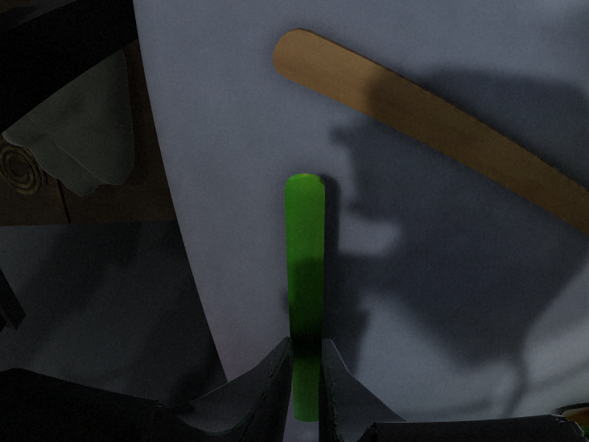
Which of the green stick at (305, 347) and the plain popsicle stick at (519, 170) is the camera farther from?
green stick
Depth estimate for the spot at pixel (86, 108), please. Measure in centimetres. Round it. Digits only.
43
Tell me how far into the scene the spot at pixel (76, 188) sits, measured from the camera. Measure in centimetres. Round it. Digits only.
50
camera to the spot at pixel (65, 180) distance pls
Measure in centimetres. Round it. Digits only.
49
Tell me the distance between the plain popsicle stick at (519, 170) and the green stick at (305, 347). Measure in centimetres. Round it. Digits only.
9
Camera-to-spot at pixel (376, 106) range? Measure in centimetres. Round it. Digits only.
9
the spot at pixel (570, 416) further from lens than the spot at pixel (385, 411)
Yes
